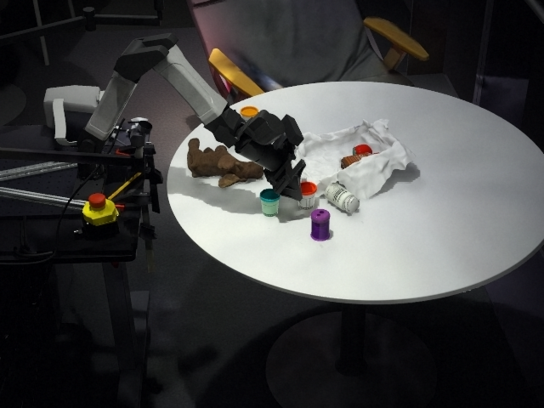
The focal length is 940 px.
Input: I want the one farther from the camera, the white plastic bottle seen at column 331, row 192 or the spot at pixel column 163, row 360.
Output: spot at pixel column 163, row 360
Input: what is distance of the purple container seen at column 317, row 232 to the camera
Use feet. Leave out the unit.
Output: 7.2
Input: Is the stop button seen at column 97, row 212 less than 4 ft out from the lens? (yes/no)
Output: No.
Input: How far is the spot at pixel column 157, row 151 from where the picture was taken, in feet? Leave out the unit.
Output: 12.9
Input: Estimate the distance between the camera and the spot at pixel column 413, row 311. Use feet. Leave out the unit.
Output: 10.2
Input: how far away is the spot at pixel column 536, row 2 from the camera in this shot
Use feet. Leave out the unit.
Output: 9.5
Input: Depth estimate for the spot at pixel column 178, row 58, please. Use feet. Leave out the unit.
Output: 6.9
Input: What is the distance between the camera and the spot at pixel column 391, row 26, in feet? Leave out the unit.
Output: 11.9
